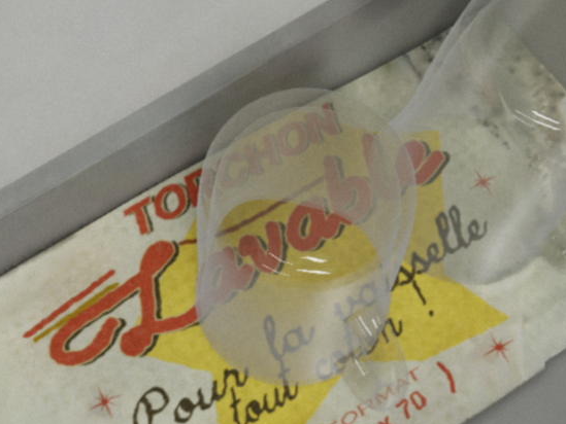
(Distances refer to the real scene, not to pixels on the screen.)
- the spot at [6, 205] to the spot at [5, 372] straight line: 12.6 cm
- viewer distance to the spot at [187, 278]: 63.7 cm
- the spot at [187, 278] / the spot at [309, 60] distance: 17.4 cm
